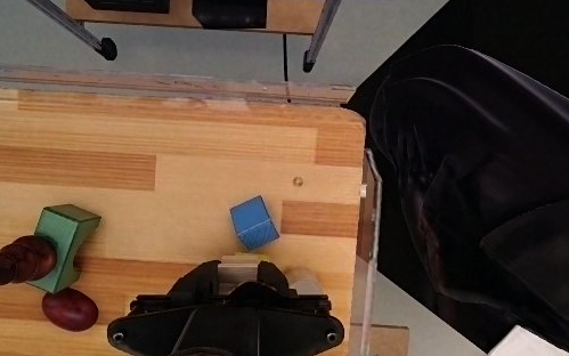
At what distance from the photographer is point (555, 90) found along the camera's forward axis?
0.305 meters

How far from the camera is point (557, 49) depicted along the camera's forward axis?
30.4cm

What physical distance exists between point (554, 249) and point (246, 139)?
0.915ft

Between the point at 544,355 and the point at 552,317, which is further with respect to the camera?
the point at 544,355

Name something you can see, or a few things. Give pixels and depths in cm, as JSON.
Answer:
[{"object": "dark red egg", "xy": [67, 312], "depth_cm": 21.0}, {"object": "dark red toy tree", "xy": [26, 252], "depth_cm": 17.2}, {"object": "green arch block", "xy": [66, 220], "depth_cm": 19.5}, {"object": "blue triangular block", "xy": [250, 217], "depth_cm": 22.0}]

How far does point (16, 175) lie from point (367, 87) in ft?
1.825

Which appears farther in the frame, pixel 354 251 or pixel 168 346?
pixel 354 251

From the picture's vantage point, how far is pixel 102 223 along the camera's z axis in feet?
0.738

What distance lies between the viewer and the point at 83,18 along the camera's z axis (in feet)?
1.868

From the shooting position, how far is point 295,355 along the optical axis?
119 mm

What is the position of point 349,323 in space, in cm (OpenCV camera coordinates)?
(5.4, 12.5, 24.1)

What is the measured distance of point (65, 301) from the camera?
0.212 meters

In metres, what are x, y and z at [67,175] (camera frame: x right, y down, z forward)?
(-0.183, -0.002, 0.222)

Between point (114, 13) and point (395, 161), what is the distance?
2.050 feet

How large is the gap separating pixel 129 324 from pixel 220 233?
12.1 centimetres

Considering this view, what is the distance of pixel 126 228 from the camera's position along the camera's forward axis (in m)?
0.226

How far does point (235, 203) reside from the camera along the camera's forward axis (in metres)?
0.233

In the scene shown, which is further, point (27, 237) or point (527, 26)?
point (527, 26)
